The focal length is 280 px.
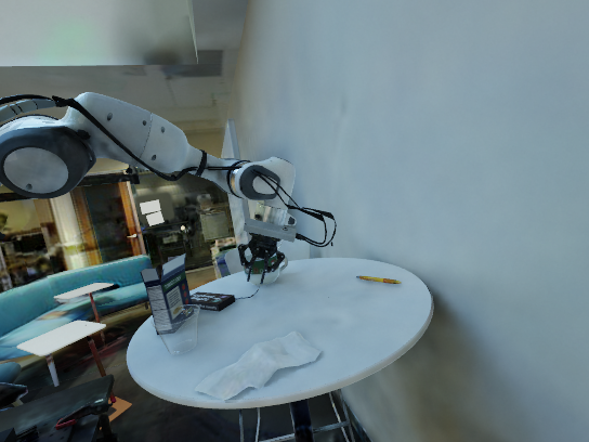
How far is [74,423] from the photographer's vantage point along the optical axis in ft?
2.082

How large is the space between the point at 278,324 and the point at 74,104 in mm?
532

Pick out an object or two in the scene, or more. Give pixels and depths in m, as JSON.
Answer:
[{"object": "small clear cup", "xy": [171, 333], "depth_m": 0.545}, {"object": "candy package", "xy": [218, 299], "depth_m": 0.782}, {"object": "white napkin", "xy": [273, 353], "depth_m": 0.469}]

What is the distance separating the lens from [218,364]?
1.664 ft

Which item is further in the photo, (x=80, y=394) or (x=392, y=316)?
(x=80, y=394)

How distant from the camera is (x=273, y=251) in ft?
2.621

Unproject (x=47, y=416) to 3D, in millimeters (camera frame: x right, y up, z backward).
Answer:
(-605, -484, -696)

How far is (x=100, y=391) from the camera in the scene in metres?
0.761

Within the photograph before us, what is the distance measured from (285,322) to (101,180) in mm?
767

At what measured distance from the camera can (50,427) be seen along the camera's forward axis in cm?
63.8

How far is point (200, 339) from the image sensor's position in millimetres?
611

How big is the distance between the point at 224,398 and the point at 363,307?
0.354 meters

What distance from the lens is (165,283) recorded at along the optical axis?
663mm

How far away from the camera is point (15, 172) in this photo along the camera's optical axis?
0.403 meters

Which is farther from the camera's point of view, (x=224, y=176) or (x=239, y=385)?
(x=224, y=176)

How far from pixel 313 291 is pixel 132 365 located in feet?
1.455

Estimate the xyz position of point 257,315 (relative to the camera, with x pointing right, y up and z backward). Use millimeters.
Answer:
(-90, -237, -684)

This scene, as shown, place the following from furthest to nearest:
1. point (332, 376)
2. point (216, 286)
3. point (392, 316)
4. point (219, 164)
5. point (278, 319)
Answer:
point (216, 286)
point (219, 164)
point (278, 319)
point (392, 316)
point (332, 376)
